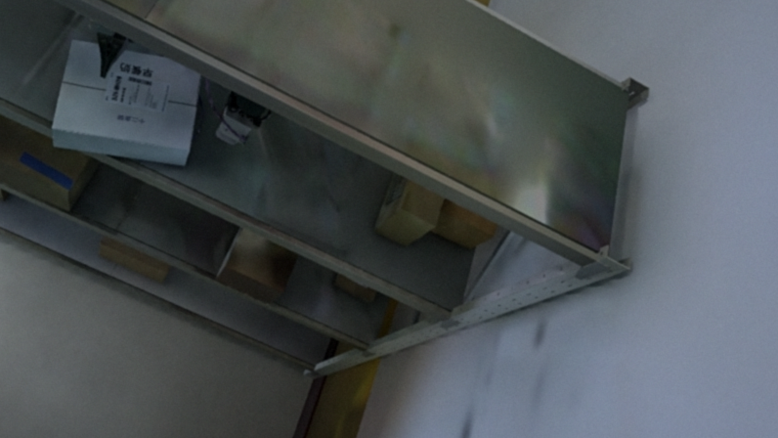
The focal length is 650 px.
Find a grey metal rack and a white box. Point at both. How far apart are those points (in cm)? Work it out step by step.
Grey metal rack: pixel (443, 81), depth ~ 114.4 cm
White box: pixel (159, 111), depth ~ 139.1 cm
Offset across the image ~ 57.9 cm
Depth offset = 139.1 - 114.4 = 24.7 cm
Distance = sqrt(offset across the image**2 + depth offset**2) = sqrt(57.9**2 + 24.7**2) = 62.9 cm
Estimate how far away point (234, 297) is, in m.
2.477
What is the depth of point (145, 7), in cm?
98.9
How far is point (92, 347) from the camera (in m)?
2.375
